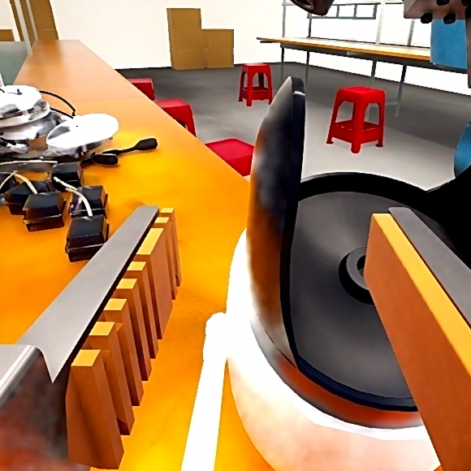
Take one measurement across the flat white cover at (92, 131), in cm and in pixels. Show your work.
True span ≈ 12.7 cm
Edges: (48, 147), (118, 123)
Span in pixels = √((118 - 48)² + (147 - 123)²) = 74 px
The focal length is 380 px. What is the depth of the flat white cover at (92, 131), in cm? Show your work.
Distance from the camera = focal length · true span / span in pixels = 380 · 12.7 / 74 = 65.2 cm
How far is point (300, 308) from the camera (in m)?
0.131
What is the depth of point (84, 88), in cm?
143.5
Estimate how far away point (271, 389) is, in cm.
12.0
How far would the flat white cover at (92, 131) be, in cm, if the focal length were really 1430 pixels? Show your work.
Distance from the camera = focal length · true span / span in pixels = 1430 · 12.7 / 74 = 245.4 cm
